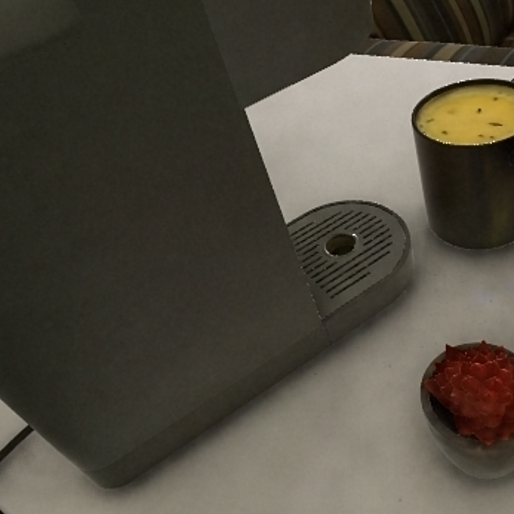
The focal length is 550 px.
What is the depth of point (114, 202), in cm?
25.0
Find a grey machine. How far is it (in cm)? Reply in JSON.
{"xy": [59, 97], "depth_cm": 21.7}
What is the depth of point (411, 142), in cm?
55.3
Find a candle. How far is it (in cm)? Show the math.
Pixel: (489, 114)
Edges: (476, 78), (476, 250)
Apparent size = 250 − 78 = 172 px
Real size ≈ 13.0 cm
Depth = focal length × real size ÷ apparent size = 550 × 13.0 ÷ 172 = 41.6 cm
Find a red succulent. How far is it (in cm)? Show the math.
Pixel: (495, 412)
Edges: (453, 463), (506, 349)
Apparent size = √((506 − 453)² + (463 − 349)²) = 126 px
Real size ≈ 6.5 cm
Depth = focal length × real size ÷ apparent size = 550 × 6.5 ÷ 126 = 28.4 cm
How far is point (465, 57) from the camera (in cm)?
75.7
